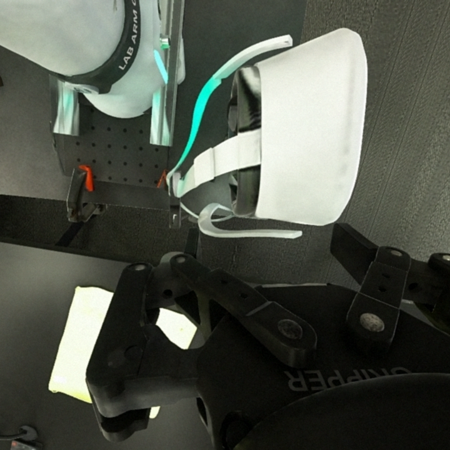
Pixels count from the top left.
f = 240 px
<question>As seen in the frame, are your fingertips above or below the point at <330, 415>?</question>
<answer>Above.</answer>
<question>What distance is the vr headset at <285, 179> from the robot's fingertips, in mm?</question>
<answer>67 mm.</answer>
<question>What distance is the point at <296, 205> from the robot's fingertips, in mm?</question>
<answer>70 mm.</answer>
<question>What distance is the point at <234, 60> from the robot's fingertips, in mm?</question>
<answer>161 mm.</answer>
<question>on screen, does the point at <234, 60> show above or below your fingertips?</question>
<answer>Above.</answer>
